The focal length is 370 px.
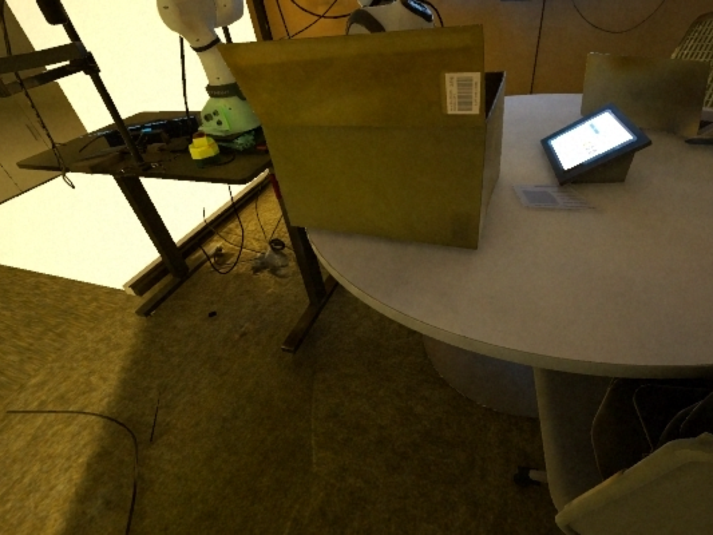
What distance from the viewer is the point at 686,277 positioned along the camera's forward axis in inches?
24.59

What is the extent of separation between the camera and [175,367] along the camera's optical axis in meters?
1.59

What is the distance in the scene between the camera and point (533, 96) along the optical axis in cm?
149.2

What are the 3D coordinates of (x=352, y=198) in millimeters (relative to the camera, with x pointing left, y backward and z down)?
(8, -817, -153)

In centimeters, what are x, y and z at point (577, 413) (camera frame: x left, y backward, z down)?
(-44.8, -73.1, 29.7)

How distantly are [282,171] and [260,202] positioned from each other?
1908 millimetres

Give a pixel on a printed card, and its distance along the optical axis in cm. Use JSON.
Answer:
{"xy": [546, 193], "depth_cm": 89.9}

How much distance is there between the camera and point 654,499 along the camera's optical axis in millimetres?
368

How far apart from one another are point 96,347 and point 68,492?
68.4 centimetres

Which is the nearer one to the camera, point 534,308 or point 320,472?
point 534,308

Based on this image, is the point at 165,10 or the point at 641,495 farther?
the point at 165,10

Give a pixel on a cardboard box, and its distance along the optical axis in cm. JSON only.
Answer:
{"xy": [388, 94], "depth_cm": 61.4}

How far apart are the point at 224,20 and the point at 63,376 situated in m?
1.58

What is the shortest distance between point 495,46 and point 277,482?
2419 mm

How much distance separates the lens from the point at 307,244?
1509 millimetres

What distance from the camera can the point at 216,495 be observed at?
1165 mm

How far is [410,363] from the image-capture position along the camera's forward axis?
1431 mm

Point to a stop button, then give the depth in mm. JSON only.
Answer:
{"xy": [206, 154], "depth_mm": 1098}

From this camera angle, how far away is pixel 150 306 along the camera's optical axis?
6.057ft

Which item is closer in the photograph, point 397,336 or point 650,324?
point 650,324
